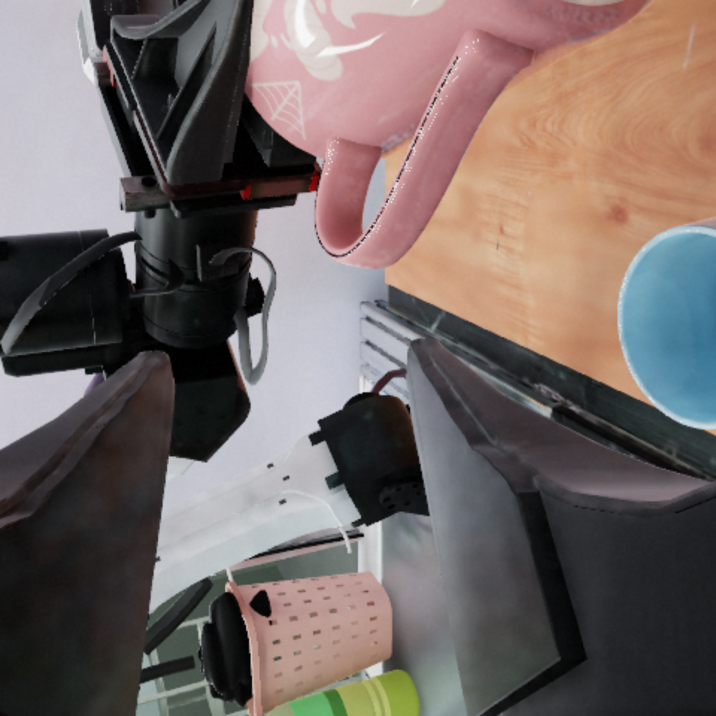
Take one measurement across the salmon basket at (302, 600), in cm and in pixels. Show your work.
Physical size ≈ 12.8 cm
Edges: (305, 578), (323, 687)
Apparent size = √((323 − 305)² + (687 − 578)²) = 110 px
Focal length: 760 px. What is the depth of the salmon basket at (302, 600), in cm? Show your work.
Depth = focal length × physical size ÷ apparent size = 760 × 12.8 ÷ 110 = 88.4 cm
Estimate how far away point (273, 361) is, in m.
0.884
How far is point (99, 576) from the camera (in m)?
0.105
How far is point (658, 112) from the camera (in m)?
0.441
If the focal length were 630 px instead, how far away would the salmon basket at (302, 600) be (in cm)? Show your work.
Depth = focal length × physical size ÷ apparent size = 630 × 12.8 ÷ 110 = 73.3 cm
